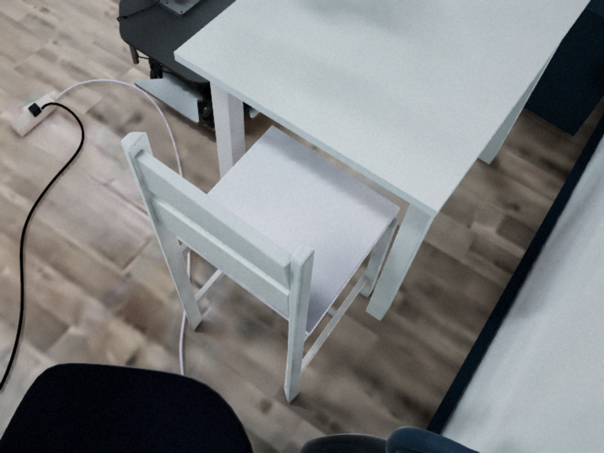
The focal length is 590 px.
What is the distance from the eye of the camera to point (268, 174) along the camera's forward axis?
1414 millimetres

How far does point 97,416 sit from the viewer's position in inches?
43.49

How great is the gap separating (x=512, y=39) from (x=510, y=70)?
0.300 feet

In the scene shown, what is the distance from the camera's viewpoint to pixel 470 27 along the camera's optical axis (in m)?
1.27

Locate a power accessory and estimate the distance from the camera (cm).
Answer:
(33, 112), 197.3 cm

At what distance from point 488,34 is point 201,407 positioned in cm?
96.8

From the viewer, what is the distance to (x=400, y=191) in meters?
1.06

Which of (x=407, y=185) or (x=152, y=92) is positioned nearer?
(x=407, y=185)

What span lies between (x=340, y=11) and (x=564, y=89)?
1.07m

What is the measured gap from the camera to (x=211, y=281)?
5.349ft

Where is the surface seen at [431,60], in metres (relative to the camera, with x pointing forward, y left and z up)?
(1.215, -0.265, 0.340)

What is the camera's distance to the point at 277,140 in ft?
4.81

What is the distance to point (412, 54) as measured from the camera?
1220 millimetres

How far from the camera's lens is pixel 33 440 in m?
1.09

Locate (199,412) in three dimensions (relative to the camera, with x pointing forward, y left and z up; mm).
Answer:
(1142, 197, -358)

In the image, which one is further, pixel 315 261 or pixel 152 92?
pixel 152 92

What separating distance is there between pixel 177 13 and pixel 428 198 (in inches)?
45.91

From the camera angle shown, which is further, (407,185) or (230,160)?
(230,160)

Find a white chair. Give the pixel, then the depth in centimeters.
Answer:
(249,232), 89.1 centimeters
